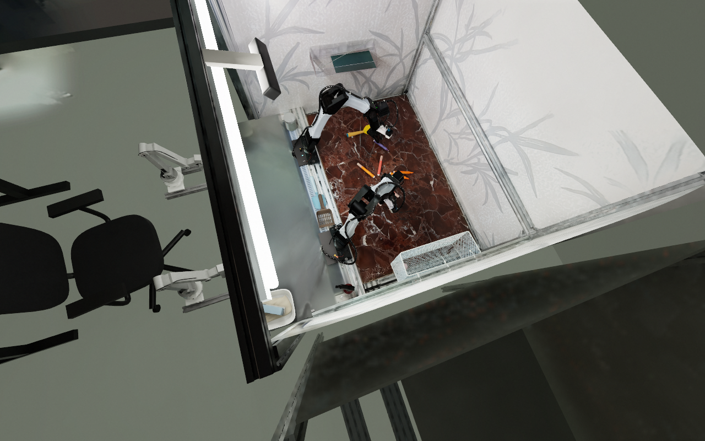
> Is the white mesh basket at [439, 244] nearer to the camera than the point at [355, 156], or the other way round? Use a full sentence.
The nearer to the camera, of the point at [355, 156] and the white mesh basket at [439, 244], is the white mesh basket at [439, 244].
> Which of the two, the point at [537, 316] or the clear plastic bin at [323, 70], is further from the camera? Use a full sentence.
Between the point at [537, 316] and the clear plastic bin at [323, 70], the greater distance from the camera belongs to the clear plastic bin at [323, 70].
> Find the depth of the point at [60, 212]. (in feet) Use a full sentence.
The depth of the point at [60, 212] is 4.8 feet.
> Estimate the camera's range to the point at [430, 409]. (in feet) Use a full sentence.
The point at [430, 409] lies at roughly 4.1 feet from the camera.
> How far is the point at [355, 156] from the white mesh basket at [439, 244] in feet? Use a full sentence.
A string stretched from the point at [355, 156] to the white mesh basket at [439, 244] would measure 2.5 feet.
